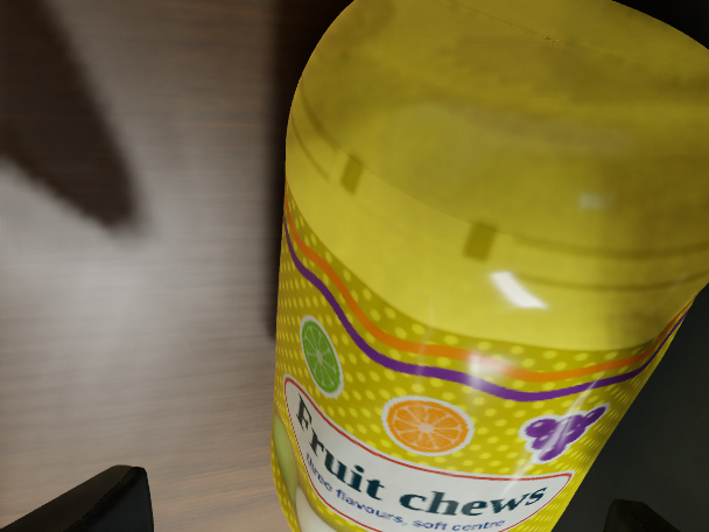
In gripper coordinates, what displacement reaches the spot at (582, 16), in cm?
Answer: 2.5 centimeters right, 6.8 centimeters up, 1.6 centimeters forward
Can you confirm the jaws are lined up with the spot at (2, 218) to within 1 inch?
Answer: No
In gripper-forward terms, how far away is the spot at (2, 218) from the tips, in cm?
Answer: Approx. 1.7 centimeters
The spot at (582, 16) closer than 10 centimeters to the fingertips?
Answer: Yes
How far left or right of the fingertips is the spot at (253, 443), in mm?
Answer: 32 millimeters left
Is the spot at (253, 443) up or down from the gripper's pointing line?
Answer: Down
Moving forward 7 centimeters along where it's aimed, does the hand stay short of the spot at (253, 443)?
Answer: No
